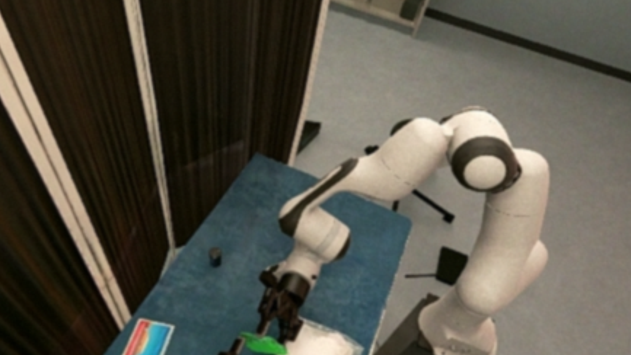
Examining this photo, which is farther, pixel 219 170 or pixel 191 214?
pixel 191 214

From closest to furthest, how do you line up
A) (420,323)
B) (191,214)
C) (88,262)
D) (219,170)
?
(88,262), (420,323), (219,170), (191,214)

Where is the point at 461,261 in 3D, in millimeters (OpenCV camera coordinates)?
(770, 445, 2226)

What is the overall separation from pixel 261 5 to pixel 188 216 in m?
0.98

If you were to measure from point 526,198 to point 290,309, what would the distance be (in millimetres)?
546

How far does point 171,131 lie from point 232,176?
406 millimetres

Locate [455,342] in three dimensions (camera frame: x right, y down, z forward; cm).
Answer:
(37.0, 43.9, 110.8)

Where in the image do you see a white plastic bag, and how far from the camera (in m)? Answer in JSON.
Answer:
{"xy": [319, 332], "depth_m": 1.085}

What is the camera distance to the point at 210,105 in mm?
1422

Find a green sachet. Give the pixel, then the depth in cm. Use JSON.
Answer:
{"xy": [260, 346], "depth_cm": 88.8}

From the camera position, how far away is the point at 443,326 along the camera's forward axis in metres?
1.10

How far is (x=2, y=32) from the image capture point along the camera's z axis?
61.7 cm

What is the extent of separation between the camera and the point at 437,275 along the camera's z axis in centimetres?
213.7

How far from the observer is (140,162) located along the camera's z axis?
133.0 cm

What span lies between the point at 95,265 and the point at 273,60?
84.0cm

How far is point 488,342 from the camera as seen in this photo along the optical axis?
1.11 meters

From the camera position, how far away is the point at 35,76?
0.72 m

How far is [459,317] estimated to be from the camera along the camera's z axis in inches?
41.17

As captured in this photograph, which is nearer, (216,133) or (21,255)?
(21,255)
